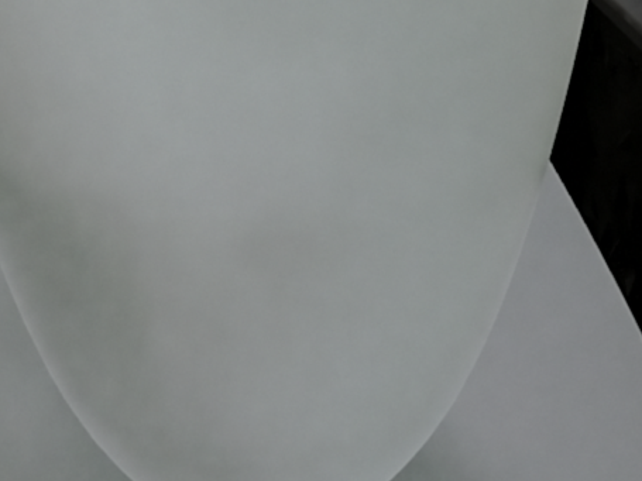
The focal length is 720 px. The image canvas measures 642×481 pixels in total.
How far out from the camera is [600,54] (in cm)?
7.1

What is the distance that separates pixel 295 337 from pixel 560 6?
3.7cm

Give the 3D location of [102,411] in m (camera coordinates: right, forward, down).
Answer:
(-0.026, 0.084, 0.021)

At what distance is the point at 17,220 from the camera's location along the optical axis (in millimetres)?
63

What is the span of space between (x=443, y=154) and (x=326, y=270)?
13 mm

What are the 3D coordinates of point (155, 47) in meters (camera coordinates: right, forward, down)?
(-0.010, 0.043, -0.012)

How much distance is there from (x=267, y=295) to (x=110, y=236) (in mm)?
14

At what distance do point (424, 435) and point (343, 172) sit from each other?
0.060m

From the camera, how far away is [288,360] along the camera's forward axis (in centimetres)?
6.8

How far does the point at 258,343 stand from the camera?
0.065 m

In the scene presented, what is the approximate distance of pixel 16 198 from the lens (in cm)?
6.0

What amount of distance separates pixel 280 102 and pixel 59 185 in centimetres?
2.0

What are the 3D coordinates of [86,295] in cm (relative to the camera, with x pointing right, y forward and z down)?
(-2.2, 6.5, 0.5)

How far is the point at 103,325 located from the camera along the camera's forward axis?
0.220ft

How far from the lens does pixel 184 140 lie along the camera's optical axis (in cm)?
4.8

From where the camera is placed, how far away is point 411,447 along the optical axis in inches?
3.95

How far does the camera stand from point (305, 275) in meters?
0.059
